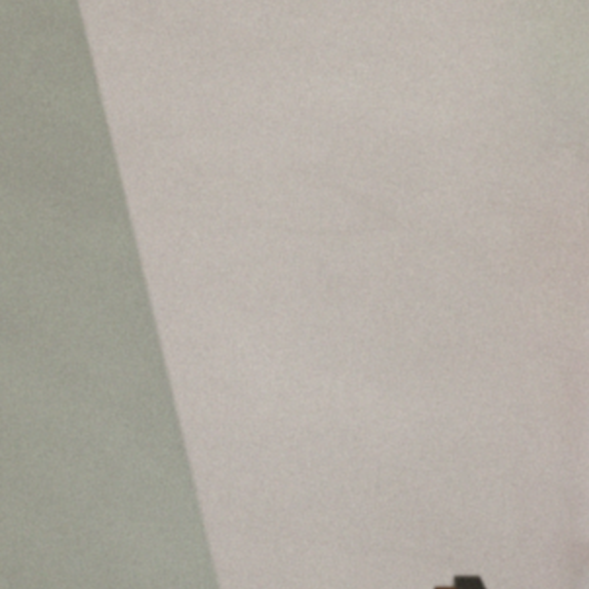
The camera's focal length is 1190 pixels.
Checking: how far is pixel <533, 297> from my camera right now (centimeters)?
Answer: Approx. 68.5 centimetres.
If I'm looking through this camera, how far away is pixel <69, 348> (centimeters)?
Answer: Approx. 64.9 centimetres.
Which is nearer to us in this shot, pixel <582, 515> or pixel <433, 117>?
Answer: Pixel <582, 515>.
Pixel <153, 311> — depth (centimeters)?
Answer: Approx. 66.4 centimetres.
